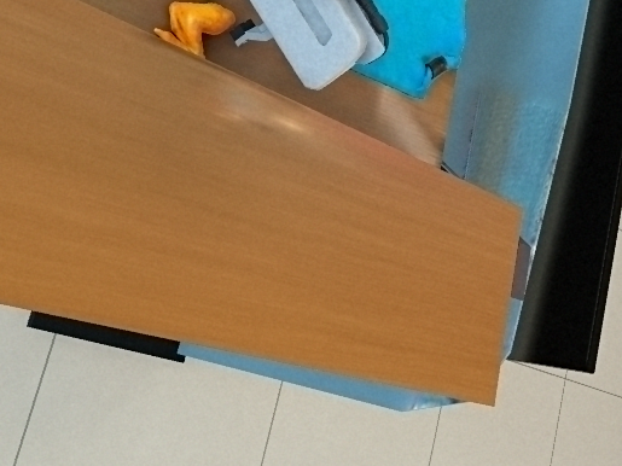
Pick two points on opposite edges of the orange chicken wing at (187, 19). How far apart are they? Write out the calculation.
Actual span: about 4.7 cm
Opposite edges: (169, 10), (217, 34)
Span in the image = sqrt((217 - 169)^2 + (34 - 10)^2) = 54 px
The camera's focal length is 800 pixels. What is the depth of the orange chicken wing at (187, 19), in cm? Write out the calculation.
Distance = focal length * actual span / span in the image = 800 * 4.7 / 54 = 69.6 cm
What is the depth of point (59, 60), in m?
0.512
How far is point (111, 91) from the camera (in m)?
0.534
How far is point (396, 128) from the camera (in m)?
0.875
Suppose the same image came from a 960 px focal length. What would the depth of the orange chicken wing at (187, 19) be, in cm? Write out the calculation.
Distance = focal length * actual span / span in the image = 960 * 4.7 / 54 = 83.6 cm
